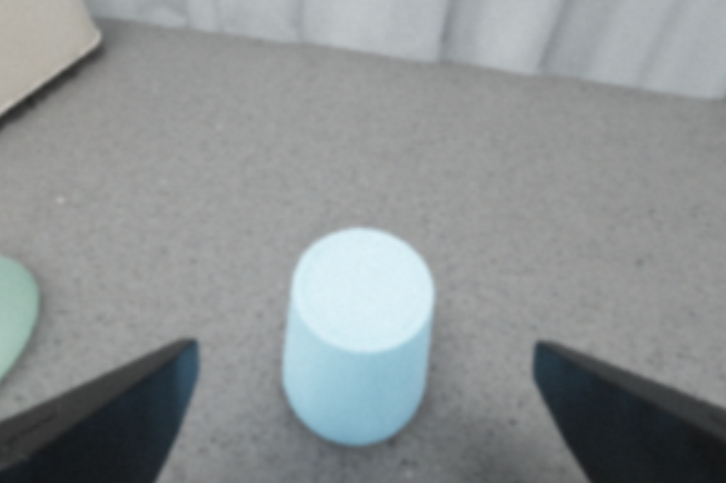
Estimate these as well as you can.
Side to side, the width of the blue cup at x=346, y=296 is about 5.5 cm.
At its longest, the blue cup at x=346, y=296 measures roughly 9.7 cm.
